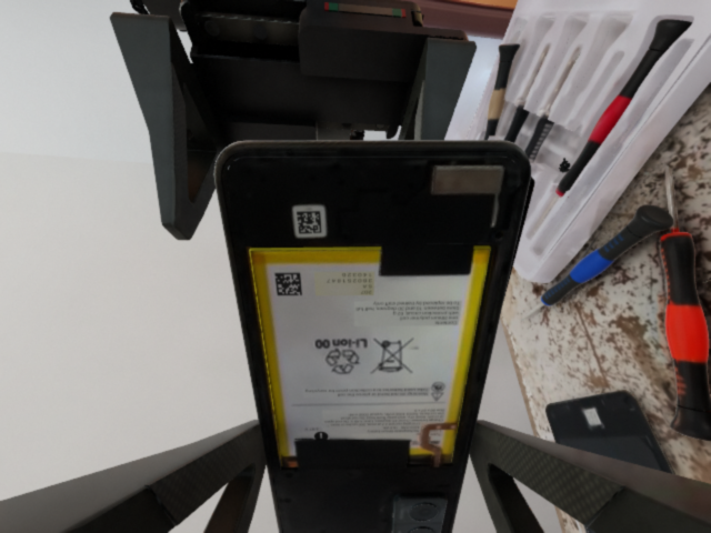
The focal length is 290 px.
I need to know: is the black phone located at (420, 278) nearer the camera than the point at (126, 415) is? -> Yes.
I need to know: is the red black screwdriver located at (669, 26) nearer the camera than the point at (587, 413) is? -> Yes.
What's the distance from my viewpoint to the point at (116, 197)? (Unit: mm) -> 752
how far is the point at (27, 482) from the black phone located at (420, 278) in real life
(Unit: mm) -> 721
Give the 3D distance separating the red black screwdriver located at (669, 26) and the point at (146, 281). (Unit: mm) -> 804
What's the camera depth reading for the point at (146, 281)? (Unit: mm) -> 641
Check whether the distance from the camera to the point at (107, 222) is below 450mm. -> No.
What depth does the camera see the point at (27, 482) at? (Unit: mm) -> 448
